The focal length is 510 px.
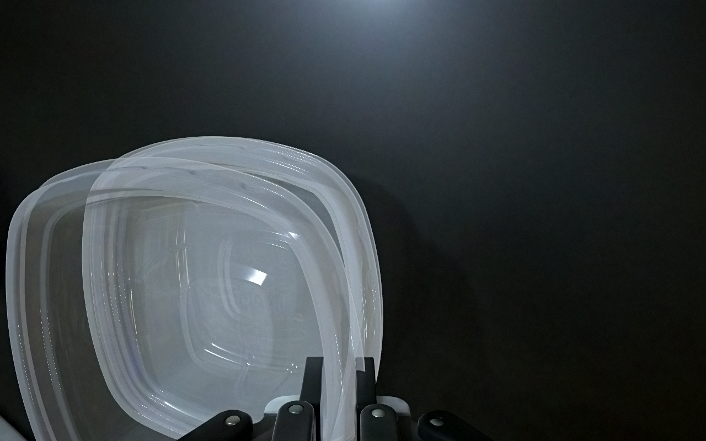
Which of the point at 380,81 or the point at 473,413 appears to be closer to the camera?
the point at 380,81

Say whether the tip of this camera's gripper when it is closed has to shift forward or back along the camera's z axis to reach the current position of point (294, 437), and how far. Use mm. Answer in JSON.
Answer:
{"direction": "back", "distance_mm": 60}

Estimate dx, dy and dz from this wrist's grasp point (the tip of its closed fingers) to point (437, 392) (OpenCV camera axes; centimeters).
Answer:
(5.6, 3.8, 9.8)

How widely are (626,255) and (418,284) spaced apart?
0.110 m

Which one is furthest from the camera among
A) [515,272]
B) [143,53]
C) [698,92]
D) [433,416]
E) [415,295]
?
[143,53]

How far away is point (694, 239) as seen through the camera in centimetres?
24.9

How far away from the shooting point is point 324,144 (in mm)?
302

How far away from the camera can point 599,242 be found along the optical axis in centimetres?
26.3

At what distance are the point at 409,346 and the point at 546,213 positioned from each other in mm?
112

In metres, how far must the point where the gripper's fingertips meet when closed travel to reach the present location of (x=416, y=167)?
0.128

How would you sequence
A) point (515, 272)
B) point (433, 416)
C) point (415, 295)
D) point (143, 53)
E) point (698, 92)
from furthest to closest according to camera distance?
1. point (143, 53)
2. point (415, 295)
3. point (515, 272)
4. point (698, 92)
5. point (433, 416)

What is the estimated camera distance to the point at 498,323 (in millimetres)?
289

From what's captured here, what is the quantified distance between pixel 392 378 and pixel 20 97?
33.1 centimetres

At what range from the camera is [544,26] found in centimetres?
25.2

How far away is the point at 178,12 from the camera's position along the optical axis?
0.317 m

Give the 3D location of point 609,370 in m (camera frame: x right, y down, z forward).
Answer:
(0.137, 0.080, 0.274)

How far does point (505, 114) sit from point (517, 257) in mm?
77

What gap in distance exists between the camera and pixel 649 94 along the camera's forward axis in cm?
24.3

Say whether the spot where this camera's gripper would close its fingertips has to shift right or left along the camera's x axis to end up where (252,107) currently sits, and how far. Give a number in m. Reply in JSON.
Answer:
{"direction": "left", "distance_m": 0.056}

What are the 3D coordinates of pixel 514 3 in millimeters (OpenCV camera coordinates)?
(80, -108, 254)

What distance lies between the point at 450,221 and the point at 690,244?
0.382 feet

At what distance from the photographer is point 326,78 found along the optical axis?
0.294 metres

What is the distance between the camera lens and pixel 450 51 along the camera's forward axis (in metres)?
0.269

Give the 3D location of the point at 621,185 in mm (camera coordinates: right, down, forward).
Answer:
(134, -17, 255)

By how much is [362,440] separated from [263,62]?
22.8 centimetres

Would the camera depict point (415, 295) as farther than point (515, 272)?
Yes
